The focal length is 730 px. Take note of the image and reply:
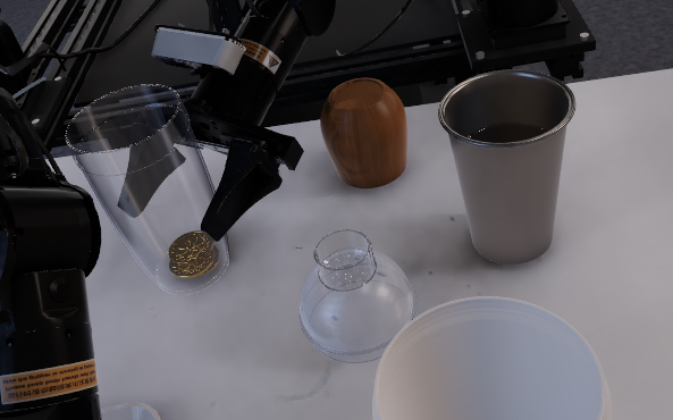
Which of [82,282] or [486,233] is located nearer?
[82,282]

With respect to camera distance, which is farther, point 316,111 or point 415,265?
point 316,111

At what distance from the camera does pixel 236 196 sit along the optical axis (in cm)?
56.5

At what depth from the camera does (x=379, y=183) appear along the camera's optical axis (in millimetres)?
643

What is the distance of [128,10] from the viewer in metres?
1.107

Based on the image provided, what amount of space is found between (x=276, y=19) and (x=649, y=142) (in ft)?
1.101

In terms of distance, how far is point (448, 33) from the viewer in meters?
0.865

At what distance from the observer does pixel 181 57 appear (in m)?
0.536

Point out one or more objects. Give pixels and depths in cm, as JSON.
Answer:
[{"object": "grey metal cup", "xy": [505, 171], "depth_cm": 47.8}, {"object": "clear cup", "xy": [128, 171], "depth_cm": 49.3}, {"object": "brown wooden cup", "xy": [361, 112], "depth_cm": 60.1}, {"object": "black wire", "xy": [111, 45], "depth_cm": 100.3}, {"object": "clear dome", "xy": [350, 305], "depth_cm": 48.5}]

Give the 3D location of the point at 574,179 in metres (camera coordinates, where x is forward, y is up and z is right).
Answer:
(0.606, 0.025, 0.199)

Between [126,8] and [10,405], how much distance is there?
866 mm

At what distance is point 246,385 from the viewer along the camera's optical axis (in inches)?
20.19

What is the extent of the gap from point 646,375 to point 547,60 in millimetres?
411

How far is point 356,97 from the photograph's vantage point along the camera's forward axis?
0.618 m

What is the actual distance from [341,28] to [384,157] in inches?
14.13

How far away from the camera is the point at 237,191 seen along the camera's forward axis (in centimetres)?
56.5

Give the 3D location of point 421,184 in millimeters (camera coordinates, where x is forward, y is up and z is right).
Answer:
(640, 23, 75)
